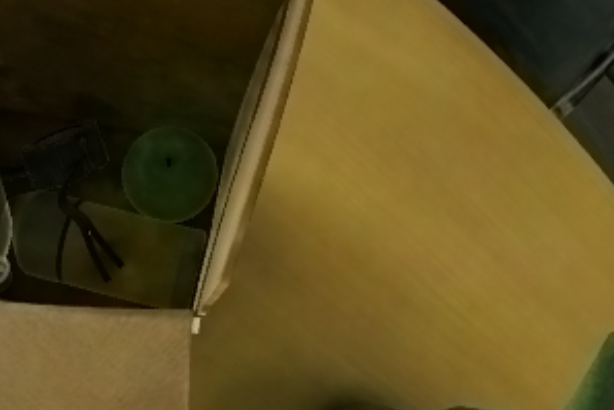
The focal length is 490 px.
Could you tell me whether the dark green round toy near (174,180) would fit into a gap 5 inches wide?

Yep.

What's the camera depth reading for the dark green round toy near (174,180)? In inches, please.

13.0 inches.

